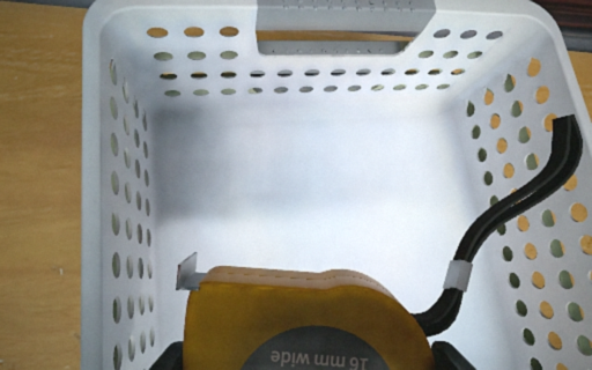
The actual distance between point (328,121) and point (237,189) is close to 7.2 cm.
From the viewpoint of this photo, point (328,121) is 23.4 cm away.
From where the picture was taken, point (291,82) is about 20.4 cm away.
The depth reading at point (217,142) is 21.7 cm.
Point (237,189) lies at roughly 21.2 cm from the camera.
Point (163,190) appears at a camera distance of 20.3 cm.
